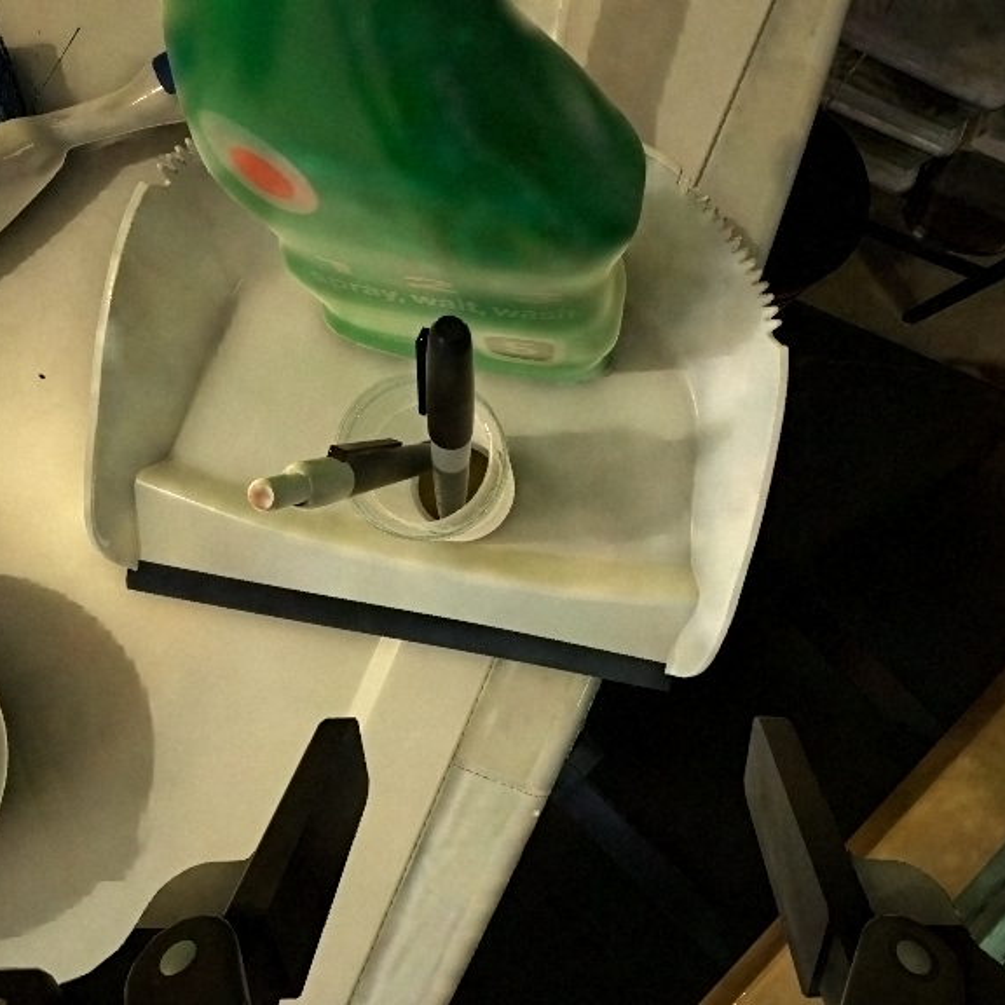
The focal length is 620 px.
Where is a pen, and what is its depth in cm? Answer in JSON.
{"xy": [339, 464], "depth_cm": 13.7}
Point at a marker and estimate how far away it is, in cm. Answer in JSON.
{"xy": [452, 484], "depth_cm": 19.6}
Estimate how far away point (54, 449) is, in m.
0.26
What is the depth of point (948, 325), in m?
1.39
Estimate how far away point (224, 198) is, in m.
0.24
